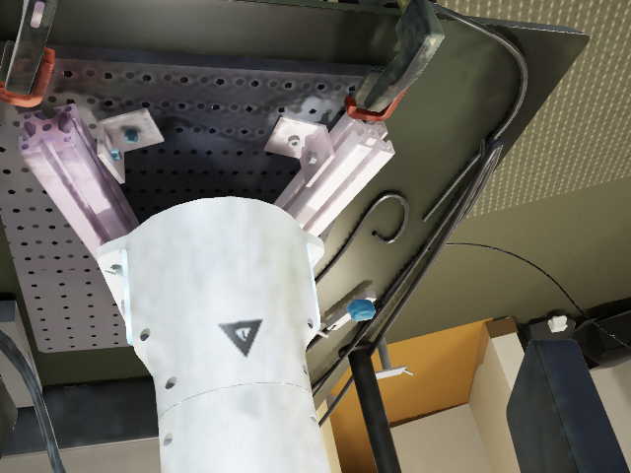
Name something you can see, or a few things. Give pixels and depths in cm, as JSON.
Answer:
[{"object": "cord", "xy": [401, 226], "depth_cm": 67.3}]

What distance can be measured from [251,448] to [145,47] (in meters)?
0.274

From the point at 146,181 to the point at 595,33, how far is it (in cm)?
142.0

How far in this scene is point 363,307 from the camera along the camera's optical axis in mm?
567

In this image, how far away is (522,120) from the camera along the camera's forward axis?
0.568 m

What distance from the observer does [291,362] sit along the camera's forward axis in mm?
421

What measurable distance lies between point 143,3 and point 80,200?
165 mm

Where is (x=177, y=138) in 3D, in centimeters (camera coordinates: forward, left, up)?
(47.8, 10.8, 7.7)

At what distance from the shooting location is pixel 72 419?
2.775 feet

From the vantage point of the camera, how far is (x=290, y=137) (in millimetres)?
496

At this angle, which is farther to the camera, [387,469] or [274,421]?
[387,469]

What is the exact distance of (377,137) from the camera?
0.488 metres

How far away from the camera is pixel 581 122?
6.081ft

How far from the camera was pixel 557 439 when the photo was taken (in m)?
0.084

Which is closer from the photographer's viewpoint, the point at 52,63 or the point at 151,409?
the point at 52,63

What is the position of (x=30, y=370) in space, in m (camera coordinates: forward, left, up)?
(0.419, 0.196, -0.092)

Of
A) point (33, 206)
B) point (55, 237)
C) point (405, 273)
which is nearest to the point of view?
point (33, 206)

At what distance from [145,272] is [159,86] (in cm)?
13.4
